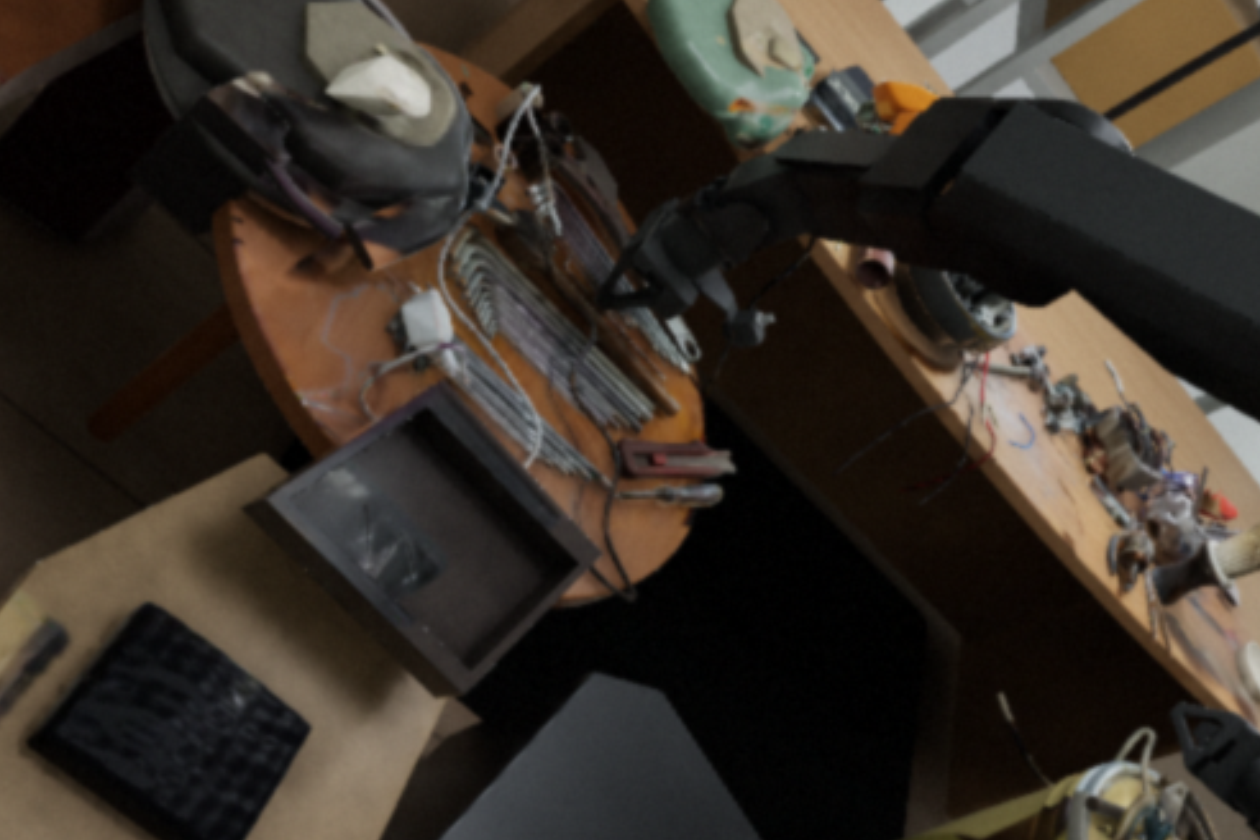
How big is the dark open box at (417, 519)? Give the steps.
Physical size ≈ 18.1 cm
Edge pixels: (340, 442), (528, 629)
Apparent size = √((528 - 340)² + (629 - 442)²) = 265 px
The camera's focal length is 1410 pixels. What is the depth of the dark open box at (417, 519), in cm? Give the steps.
Distance from the camera = focal length × physical size / apparent size = 1410 × 18.1 / 265 = 96.3 cm
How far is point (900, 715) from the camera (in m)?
2.083
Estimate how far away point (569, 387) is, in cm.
119.1
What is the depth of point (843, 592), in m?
2.106
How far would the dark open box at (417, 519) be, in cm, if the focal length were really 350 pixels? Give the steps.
Distance from the camera = focal length × physical size / apparent size = 350 × 18.1 / 265 = 23.9 cm
